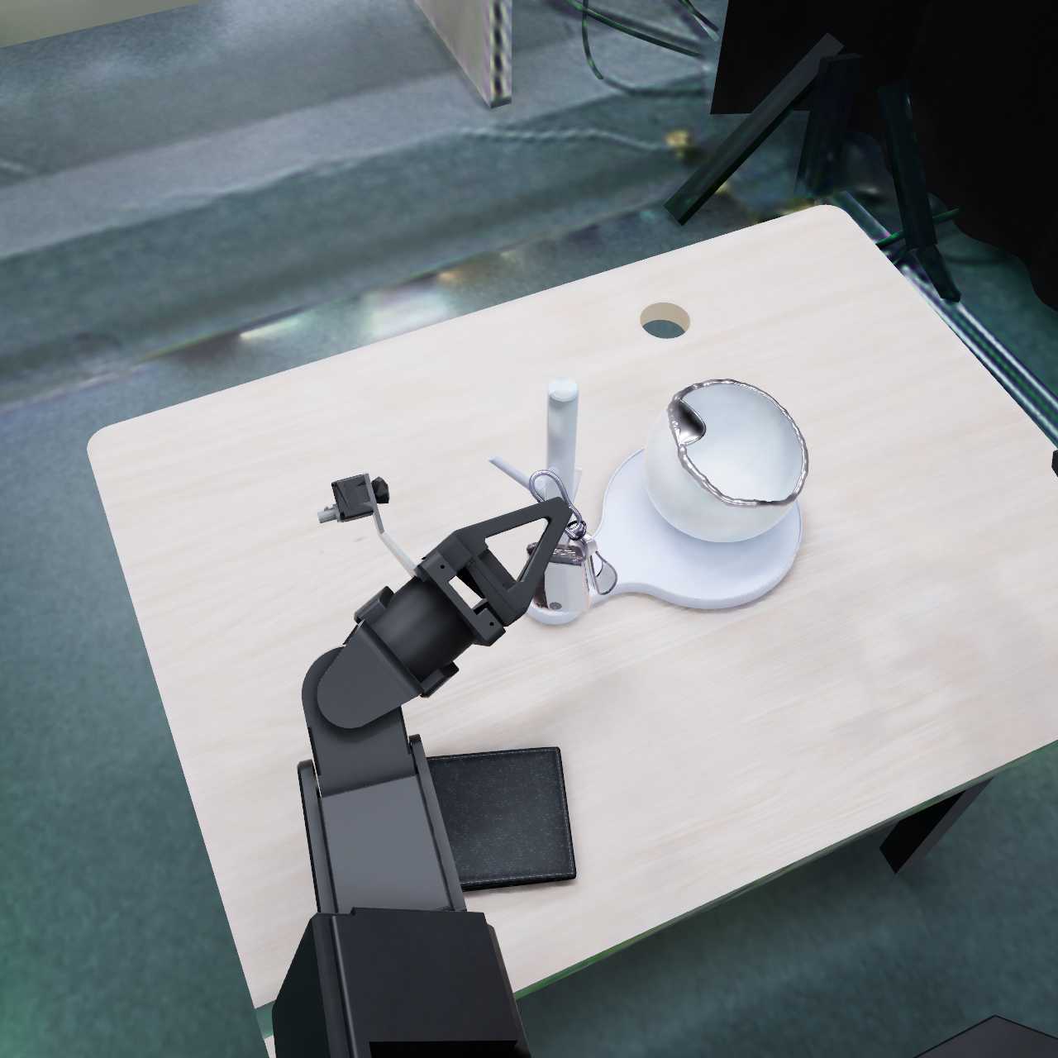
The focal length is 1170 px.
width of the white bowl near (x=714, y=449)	12.8 cm
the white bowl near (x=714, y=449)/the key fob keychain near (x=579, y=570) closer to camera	the key fob keychain
